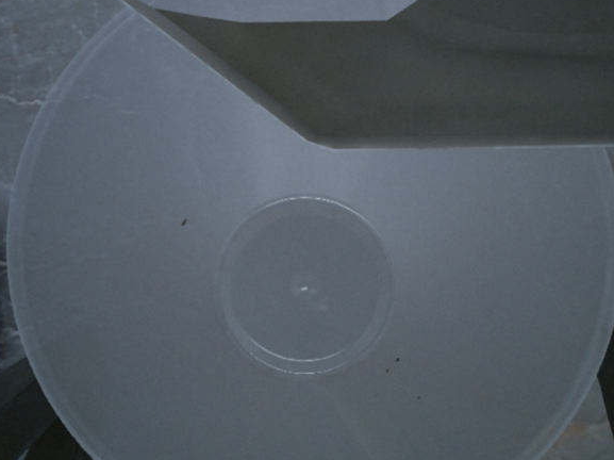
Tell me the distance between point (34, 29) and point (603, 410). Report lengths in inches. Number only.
8.0
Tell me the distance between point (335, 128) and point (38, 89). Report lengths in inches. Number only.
7.2
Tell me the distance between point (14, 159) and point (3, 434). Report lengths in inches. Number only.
4.7
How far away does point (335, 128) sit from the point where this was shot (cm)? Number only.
2.1
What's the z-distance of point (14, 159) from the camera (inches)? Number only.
6.9
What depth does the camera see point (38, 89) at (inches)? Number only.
7.1
